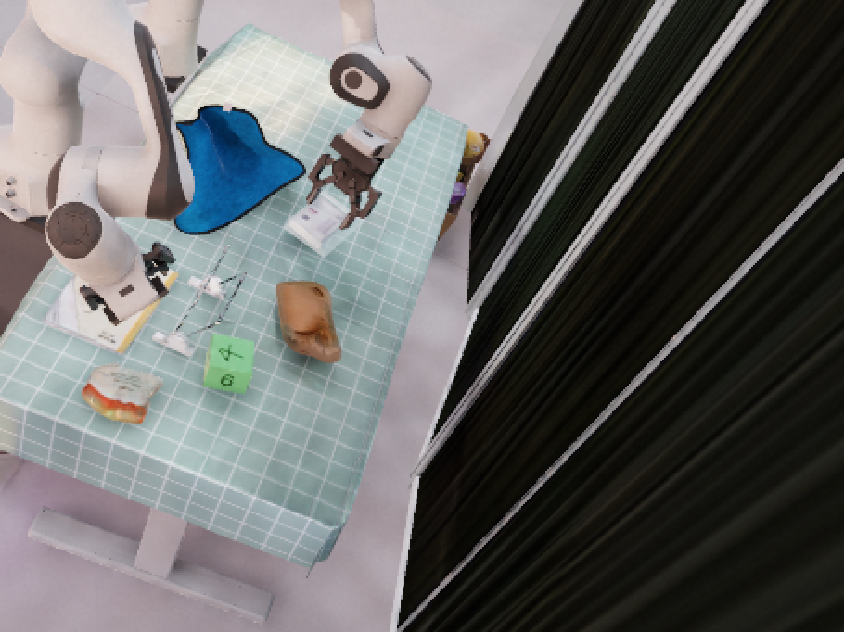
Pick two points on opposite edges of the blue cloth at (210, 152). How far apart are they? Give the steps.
Physical size ≈ 21.8 cm
Edge pixels: (188, 120), (250, 211)
Apparent size = √((250 - 188)² + (211 - 120)²) = 110 px
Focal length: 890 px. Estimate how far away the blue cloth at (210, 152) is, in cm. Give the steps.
Depth = focal length · physical size / apparent size = 890 · 21.8 / 110 = 176.4 cm
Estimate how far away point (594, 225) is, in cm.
167.6
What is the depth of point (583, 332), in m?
1.568
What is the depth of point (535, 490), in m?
1.488
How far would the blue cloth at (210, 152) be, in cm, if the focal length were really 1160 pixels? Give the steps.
Depth = focal length · physical size / apparent size = 1160 · 21.8 / 110 = 229.9 cm
